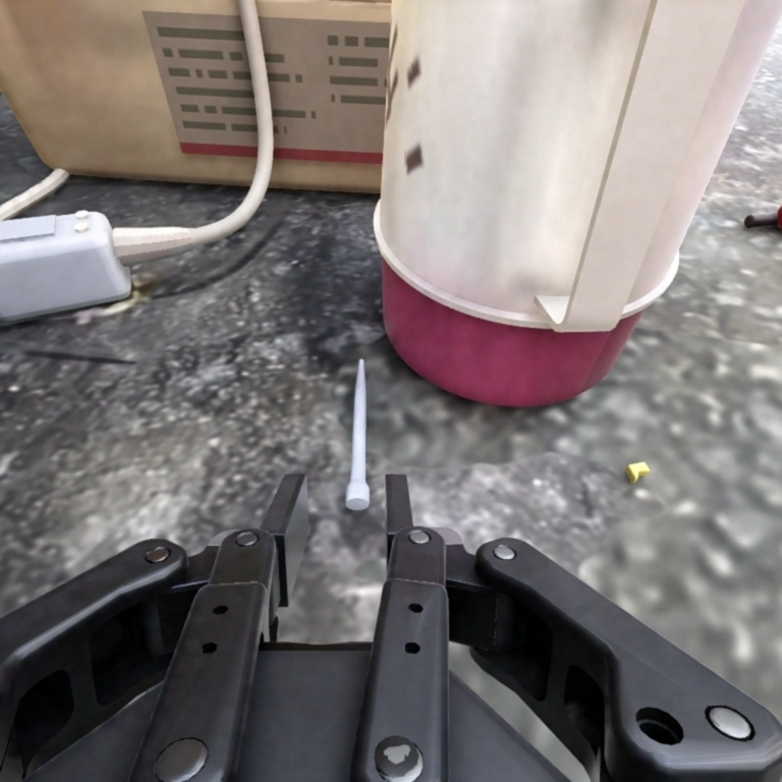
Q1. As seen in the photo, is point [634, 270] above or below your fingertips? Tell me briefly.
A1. Point [634, 270] appears above the fingertips in the photo.

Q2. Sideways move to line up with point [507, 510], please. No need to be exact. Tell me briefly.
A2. Looks like 7 cm to the right.

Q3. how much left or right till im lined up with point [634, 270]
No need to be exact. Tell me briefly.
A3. 9 cm to the right, more or less.

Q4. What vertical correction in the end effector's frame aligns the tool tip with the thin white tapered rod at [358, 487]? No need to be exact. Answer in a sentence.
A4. Shift 2 cm down.

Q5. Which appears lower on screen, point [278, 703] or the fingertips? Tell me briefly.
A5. In the photo, point [278, 703] appears lower than the fingertips.

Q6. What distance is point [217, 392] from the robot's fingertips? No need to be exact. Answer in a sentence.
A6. That's about 13 cm.

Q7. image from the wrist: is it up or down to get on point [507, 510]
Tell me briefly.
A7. Down in the wrist-cam view.

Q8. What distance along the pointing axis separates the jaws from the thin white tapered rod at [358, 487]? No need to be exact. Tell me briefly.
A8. Something like 5 cm.

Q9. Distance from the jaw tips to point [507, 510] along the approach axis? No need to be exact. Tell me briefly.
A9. Approx. 5 cm.

